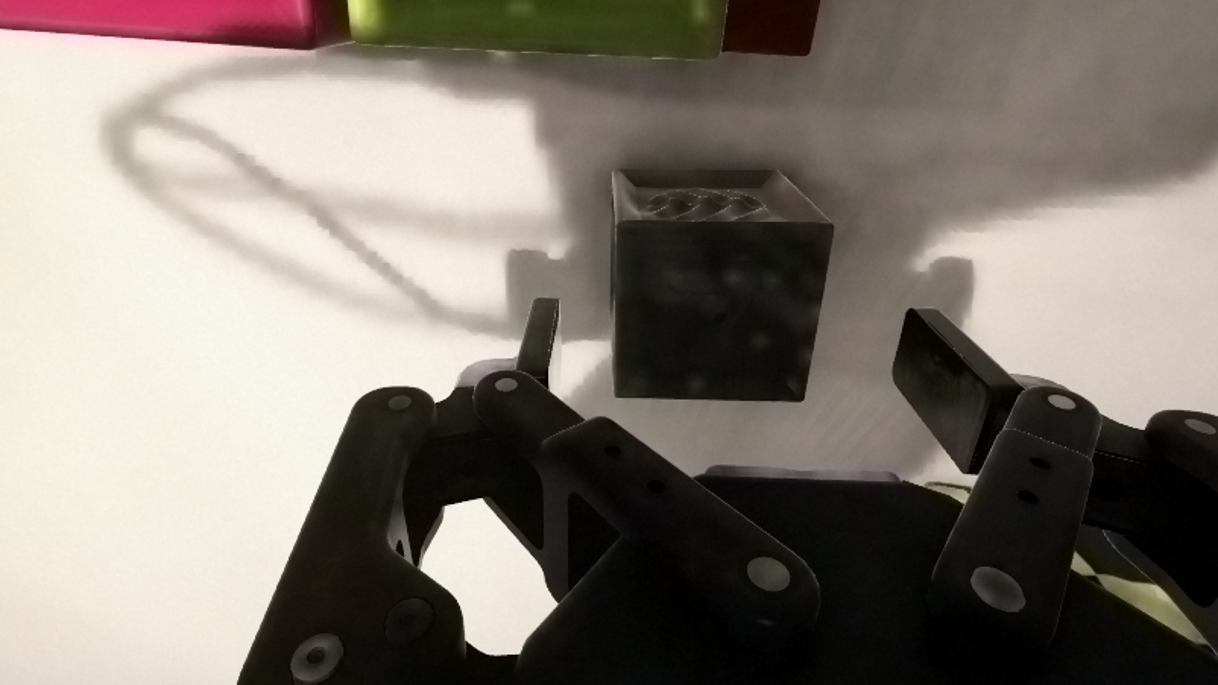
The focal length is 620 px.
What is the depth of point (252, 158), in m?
0.209
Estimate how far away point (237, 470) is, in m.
0.266
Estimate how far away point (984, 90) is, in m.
0.190
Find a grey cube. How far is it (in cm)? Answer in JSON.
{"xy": [690, 262], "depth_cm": 16.4}
